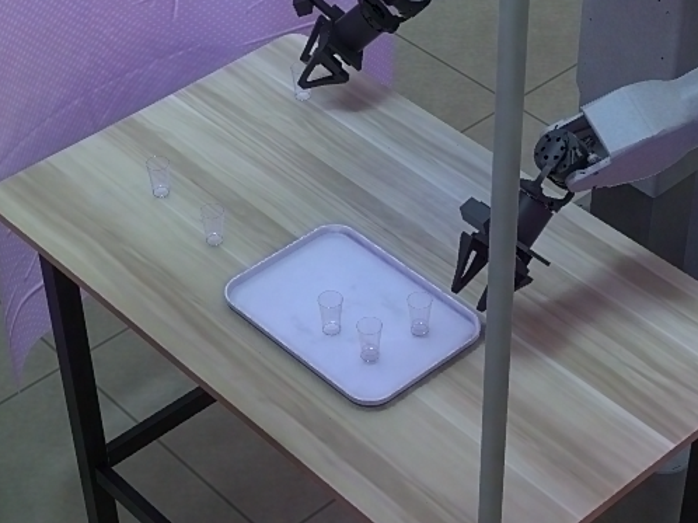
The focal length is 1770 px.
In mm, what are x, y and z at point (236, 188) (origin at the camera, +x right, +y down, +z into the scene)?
(-163, -105, 2564)

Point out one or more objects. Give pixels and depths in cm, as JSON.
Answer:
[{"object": "clear shot glass", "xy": [330, 306], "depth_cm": 232.3}]

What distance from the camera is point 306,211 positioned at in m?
2.52

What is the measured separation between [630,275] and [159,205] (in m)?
0.68

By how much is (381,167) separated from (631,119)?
0.49 metres

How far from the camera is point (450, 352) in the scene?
2.28 m

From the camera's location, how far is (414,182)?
256.5 centimetres

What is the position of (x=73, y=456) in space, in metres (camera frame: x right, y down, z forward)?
(-0.494, 0.350, 3.179)

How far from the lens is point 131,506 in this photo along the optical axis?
9.429ft

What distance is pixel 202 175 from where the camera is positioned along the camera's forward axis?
8.489ft

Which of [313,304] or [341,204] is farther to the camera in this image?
[341,204]

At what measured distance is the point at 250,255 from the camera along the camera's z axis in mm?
2452

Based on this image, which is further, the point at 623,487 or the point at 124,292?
the point at 124,292

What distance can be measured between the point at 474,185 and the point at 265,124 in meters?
0.34

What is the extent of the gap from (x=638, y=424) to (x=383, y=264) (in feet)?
1.44

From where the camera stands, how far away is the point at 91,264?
2446 millimetres

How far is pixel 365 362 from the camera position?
89.98 inches

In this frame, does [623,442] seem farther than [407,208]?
No
